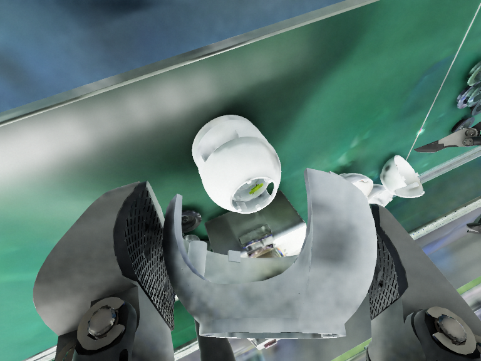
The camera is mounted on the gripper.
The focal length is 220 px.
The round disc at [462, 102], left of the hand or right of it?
Right
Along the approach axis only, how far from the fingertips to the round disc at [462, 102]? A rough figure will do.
27 centimetres
